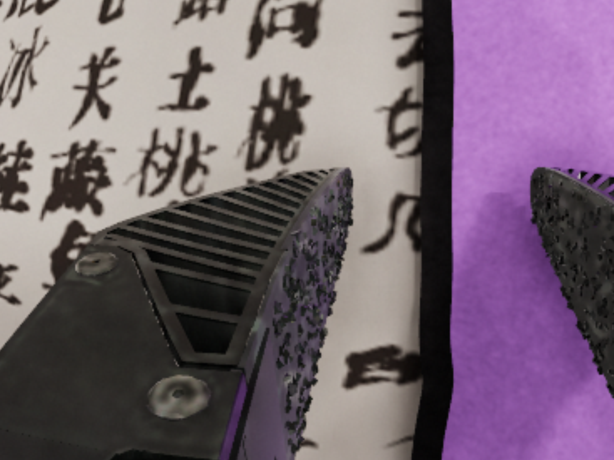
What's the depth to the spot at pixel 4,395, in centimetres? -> roughly 4.3 cm
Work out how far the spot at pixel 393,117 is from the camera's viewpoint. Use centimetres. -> roughly 12.7 cm
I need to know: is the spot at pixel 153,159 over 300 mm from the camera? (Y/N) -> N
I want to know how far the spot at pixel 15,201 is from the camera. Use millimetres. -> roughly 152 mm
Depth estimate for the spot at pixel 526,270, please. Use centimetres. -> roughly 11.7 cm
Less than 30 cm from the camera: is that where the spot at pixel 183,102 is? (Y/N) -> Y
